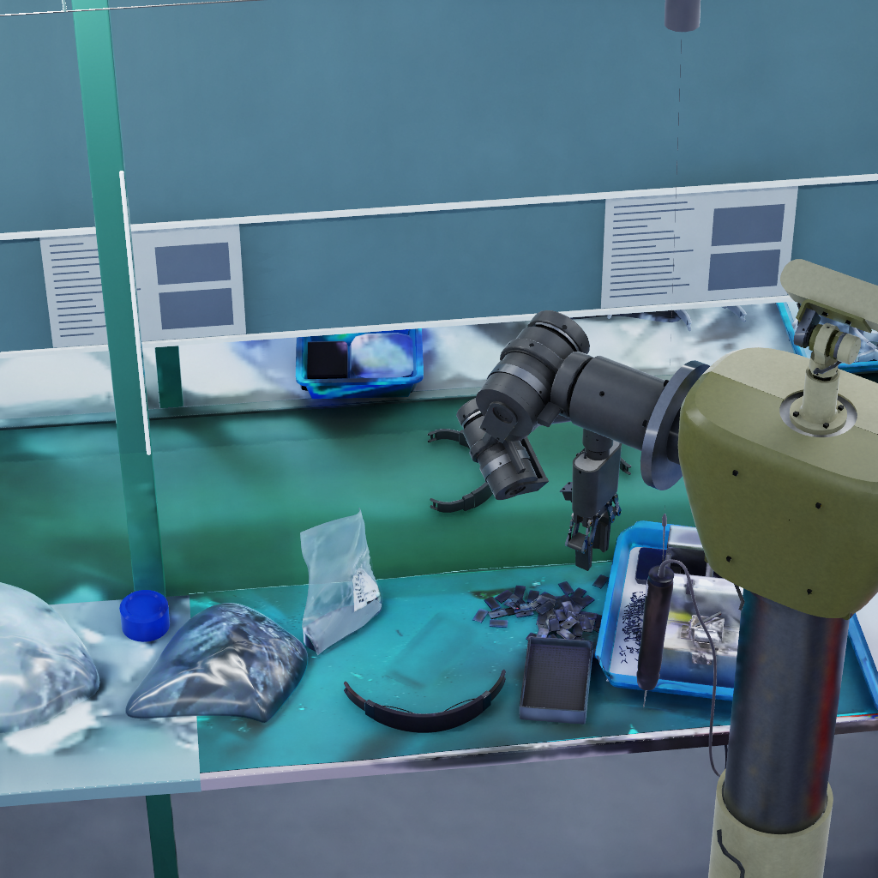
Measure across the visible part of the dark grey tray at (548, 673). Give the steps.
Physical size ≈ 10.0 cm
Opposite edges: (523, 676), (589, 683)
Apparent size = sqrt((589 - 523)^2 + (683 - 676)^2) = 66 px
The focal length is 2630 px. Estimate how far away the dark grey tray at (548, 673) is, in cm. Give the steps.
Depth = focal length * physical size / apparent size = 2630 * 10.0 / 66 = 398.5 cm
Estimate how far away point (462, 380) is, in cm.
450.4
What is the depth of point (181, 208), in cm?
389.8
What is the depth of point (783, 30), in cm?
381.9
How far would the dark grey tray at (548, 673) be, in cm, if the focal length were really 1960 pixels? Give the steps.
Depth = focal length * physical size / apparent size = 1960 * 10.0 / 66 = 297.0 cm
